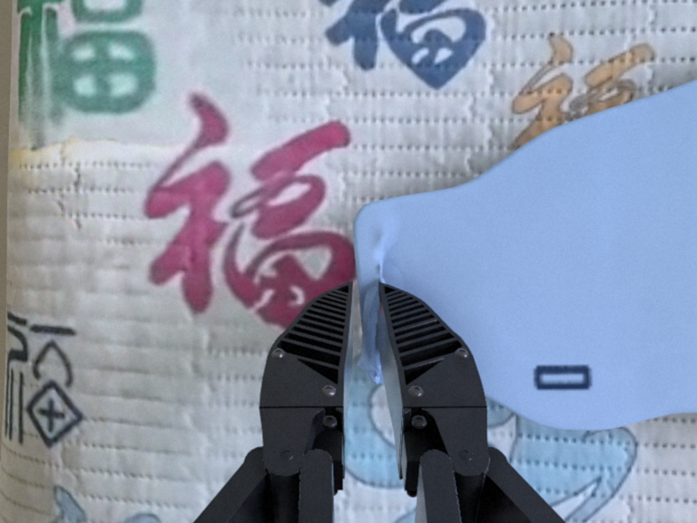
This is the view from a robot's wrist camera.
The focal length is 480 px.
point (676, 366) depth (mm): 187
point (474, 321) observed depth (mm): 189
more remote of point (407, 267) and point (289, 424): point (407, 267)
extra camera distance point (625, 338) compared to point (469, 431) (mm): 70
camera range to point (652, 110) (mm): 182
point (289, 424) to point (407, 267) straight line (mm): 88
